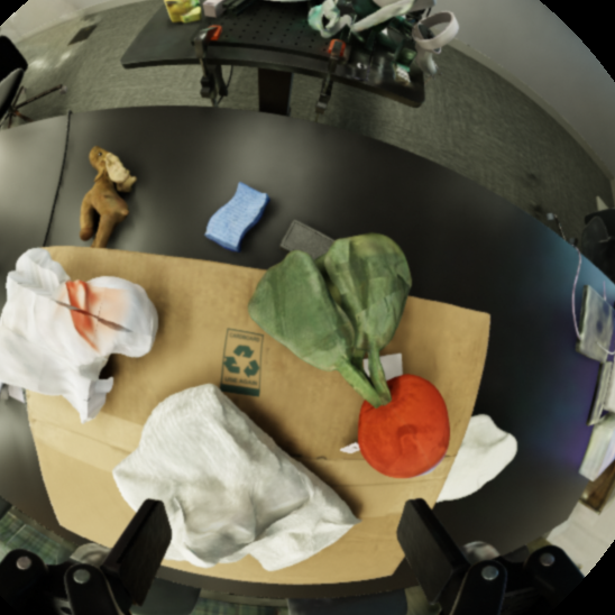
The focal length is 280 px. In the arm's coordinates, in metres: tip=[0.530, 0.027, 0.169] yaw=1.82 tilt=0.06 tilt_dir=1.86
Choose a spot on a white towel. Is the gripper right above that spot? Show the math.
White towel: pixel (273, 515)
Where the gripper would land: (276, 402)
Gap right in the picture ≈ -0.004 m
Gap up in the picture ≈ -0.087 m
Picture right, in the arm's axes = (cos(yaw), sin(yaw)) = (cos(1.82), sin(1.82)) = (-0.247, 0.969)
Picture up, in the arm's axes = (-sin(yaw), cos(yaw)) = (-0.969, -0.247)
Move = gap right * picture right + gap up * picture up = -0.004 * (-0.247, 0.969) + (-0.087) * (-0.969, -0.247) = (0.085, 0.018) m
New position = tip + move = (0.530, 0.027) + (0.085, 0.018) = (0.615, 0.045) m
Distance to move = sqrt(0.085^2 + 0.018^2) = 0.087 m
Lined up (within 0.02 m)? 0.087 >= 0.02, so no
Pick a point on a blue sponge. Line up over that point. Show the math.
Blue sponge: pixel (231, 223)
Where the gripper would land: (276, 402)
Gap right in the picture ≈ -0.066 m
Gap up in the picture ≈ 0.207 m
Picture right, in the arm's axes = (cos(yaw), sin(yaw)) = (cos(1.82), sin(1.82)) = (-0.247, 0.969)
Picture up, in the arm's axes = (-sin(yaw), cos(yaw)) = (-0.969, -0.247)
Move = gap right * picture right + gap up * picture up = -0.066 * (-0.247, 0.969) + 0.207 * (-0.969, -0.247) = (-0.184, -0.115) m
New position = tip + move = (0.530, 0.027) + (-0.184, -0.115) = (0.346, -0.088) m
Distance to move = sqrt((-0.184)^2 + (-0.115)^2) = 0.217 m
Lined up before moving (within 0.02 m)? 0.217 >= 0.02, so no
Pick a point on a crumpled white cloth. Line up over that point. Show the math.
Crumpled white cloth: pixel (89, 323)
Where the gripper would land: (276, 402)
Gap right in the picture ≈ -0.127 m
Gap up in the picture ≈ 0.065 m
Picture right, in the arm's axes = (cos(yaw), sin(yaw)) = (cos(1.82), sin(1.82)) = (-0.247, 0.969)
Picture up, in the arm's axes = (-sin(yaw), cos(yaw)) = (-0.969, -0.247)
Move = gap right * picture right + gap up * picture up = -0.127 * (-0.247, 0.969) + 0.065 * (-0.969, -0.247) = (-0.032, -0.139) m
New position = tip + move = (0.530, 0.027) + (-0.032, -0.139) = (0.498, -0.112) m
Distance to move = sqrt((-0.032)^2 + (-0.139)^2) = 0.143 m
Lined up before moving (within 0.02 m)? 0.143 >= 0.02, so no
